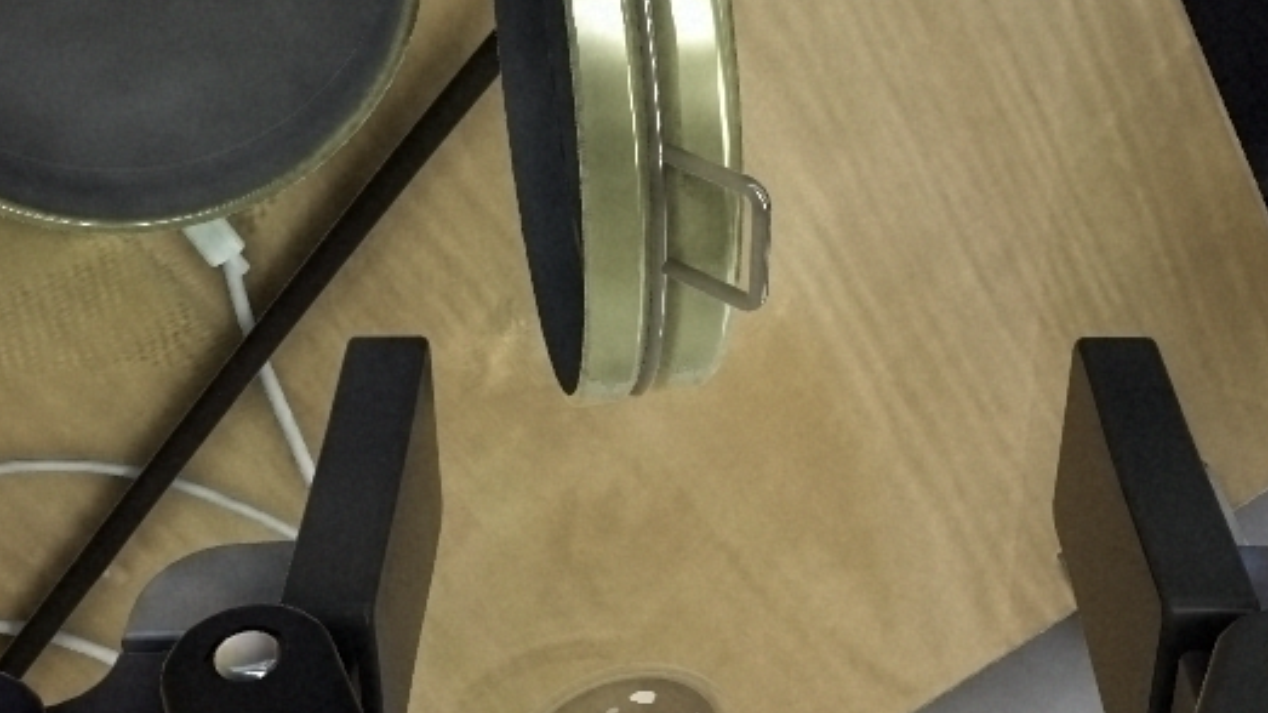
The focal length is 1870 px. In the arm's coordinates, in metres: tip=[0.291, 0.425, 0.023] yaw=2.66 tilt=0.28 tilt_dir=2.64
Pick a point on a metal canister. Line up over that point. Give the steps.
Metal canister: pixel (202, 49)
Spot straight below the gripper: (646, 214)
Gap right in the picture ≈ -0.044 m
Gap up in the picture ≈ -0.043 m, after correcting for the viewing angle (in raw pixels, the point is above the landing spot)
Picture right, in the arm's axes = (cos(yaw), sin(yaw)) = (cos(2.66), sin(2.66)) = (-0.886, 0.463)
Picture up, in the arm's axes = (-sin(yaw), cos(yaw)) = (-0.463, -0.886)
Move = gap right × picture right + gap up × picture up = -0.044 × (-0.886, 0.463) + (-0.043) × (-0.463, -0.886) = (0.059, 0.018) m
Goal = tip + move = (0.291, 0.425) + (0.059, 0.018) = (0.350, 0.443) m
Distance to move = √(0.059² + 0.018²) = 0.062 m
Lined up before the move (within 0.02 m)? 0.062 ≥ 0.02, so no
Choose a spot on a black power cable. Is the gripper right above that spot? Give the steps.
Black power cable: pixel (406, 166)
Spot straight below the gripper: (646, 214)
Gap right in the picture ≈ 0.001 m
Gap up in the picture ≈ -0.114 m, after correcting for the viewing angle (in raw pixels, the point is above the landing spot)
Picture right, in the arm's axes = (cos(yaw), sin(yaw)) = (cos(2.66), sin(2.66)) = (-0.886, 0.463)
Picture up, in the arm's axes = (-sin(yaw), cos(yaw)) = (-0.463, -0.886)
Move = gap right × picture right + gap up × picture up = 0.001 × (-0.886, 0.463) + (-0.114) × (-0.463, -0.886) = (0.052, 0.101) m
Goal = tip + move = (0.291, 0.425) + (0.052, 0.101) = (0.343, 0.526) m
Distance to move = √(0.052² + 0.101²) = 0.114 m
Lined up (within 0.02 m)? 0.114 ≥ 0.02, so no
